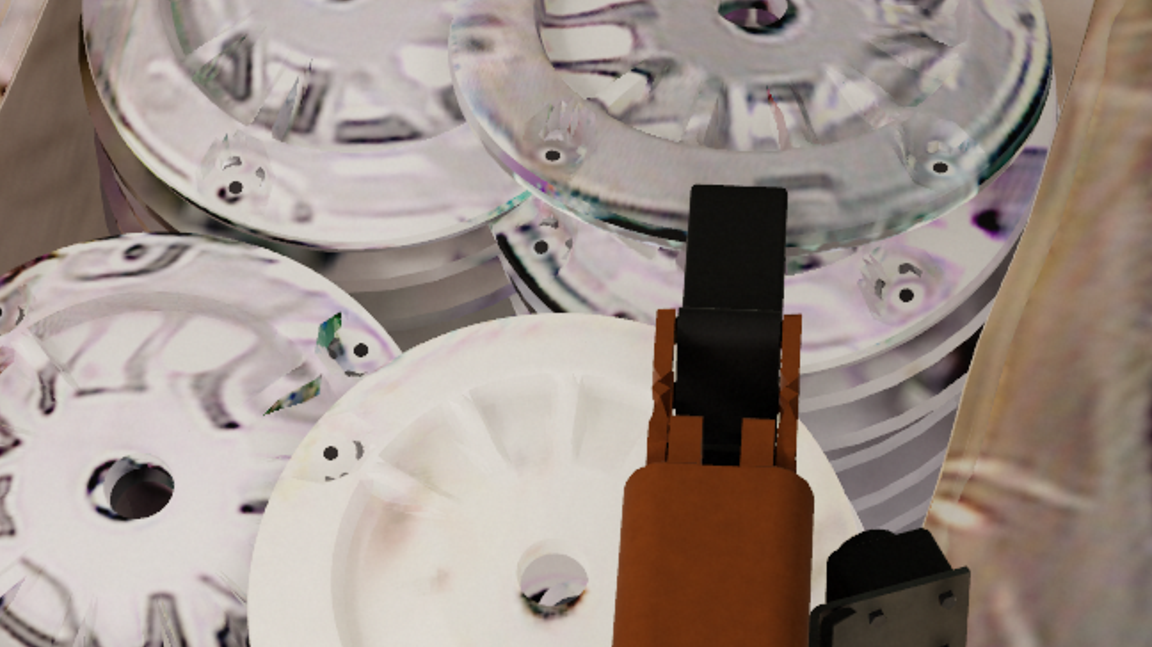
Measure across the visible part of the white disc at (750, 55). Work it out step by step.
Physical size ≈ 14.0 cm
Endpoints: (448, 55), (1052, 55)
Size in the image = 1052 − 448 = 604 px
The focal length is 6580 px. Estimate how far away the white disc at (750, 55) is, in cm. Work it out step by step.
Depth = focal length × physical size / size in the image = 6580 × 14.0 / 604 = 152.5 cm
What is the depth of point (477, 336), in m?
1.526
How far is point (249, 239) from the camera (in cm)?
158.7
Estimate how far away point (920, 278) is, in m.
1.544
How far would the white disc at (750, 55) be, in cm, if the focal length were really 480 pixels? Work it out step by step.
Depth = focal length × physical size / size in the image = 480 × 14.0 / 604 = 11.1 cm
